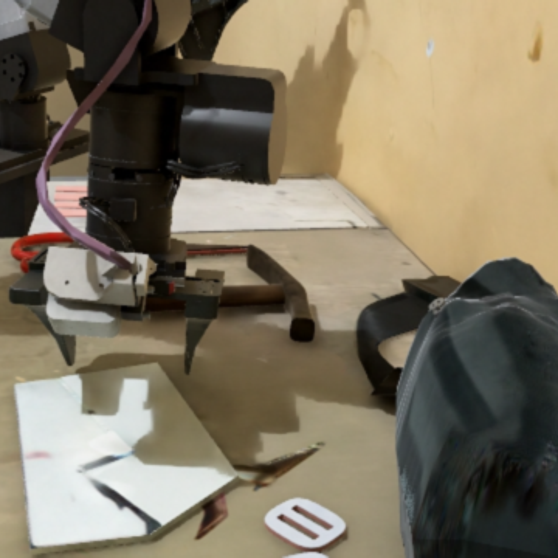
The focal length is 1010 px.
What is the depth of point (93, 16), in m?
0.604
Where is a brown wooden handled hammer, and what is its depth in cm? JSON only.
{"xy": [293, 289], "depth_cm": 87.3}
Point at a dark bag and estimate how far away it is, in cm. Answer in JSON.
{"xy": [513, 397], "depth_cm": 48.3}
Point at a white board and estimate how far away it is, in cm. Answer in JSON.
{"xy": [73, 433], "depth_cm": 66.3}
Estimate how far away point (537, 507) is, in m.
0.445
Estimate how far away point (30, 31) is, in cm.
117.9
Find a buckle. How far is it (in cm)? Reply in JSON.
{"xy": [285, 532], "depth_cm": 58.4}
